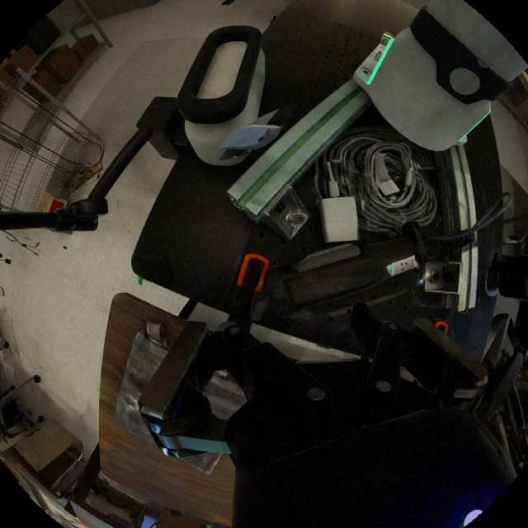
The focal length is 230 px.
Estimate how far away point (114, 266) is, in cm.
98.2
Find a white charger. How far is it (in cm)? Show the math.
Pixel: (334, 223)
Opposite edges: (321, 223), (357, 219)
Size in pixels = √((357 - 321)² + (223 - 219)²) = 36 px
Real size ≈ 3.9 cm
Distance = focal length × real size / size in pixels = 230 × 3.9 / 36 = 24.9 cm
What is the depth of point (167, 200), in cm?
27.3
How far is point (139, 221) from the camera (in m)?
0.991
